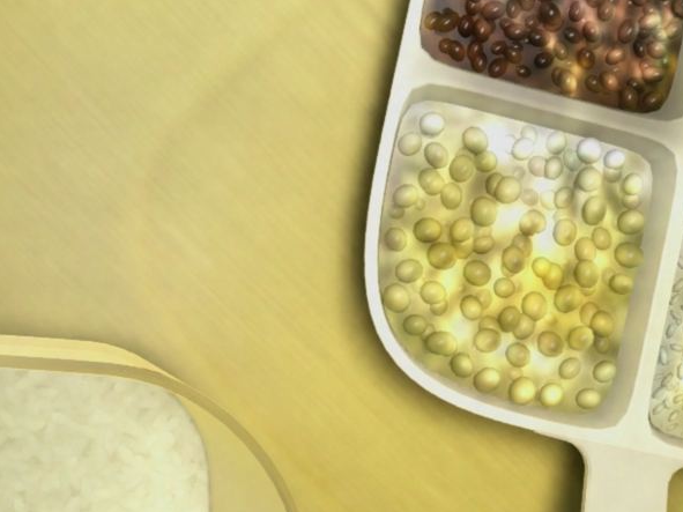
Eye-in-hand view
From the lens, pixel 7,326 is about 29 centimetres away.
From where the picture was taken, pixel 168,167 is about 30 centimetres away.
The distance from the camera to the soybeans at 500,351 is 31 centimetres.
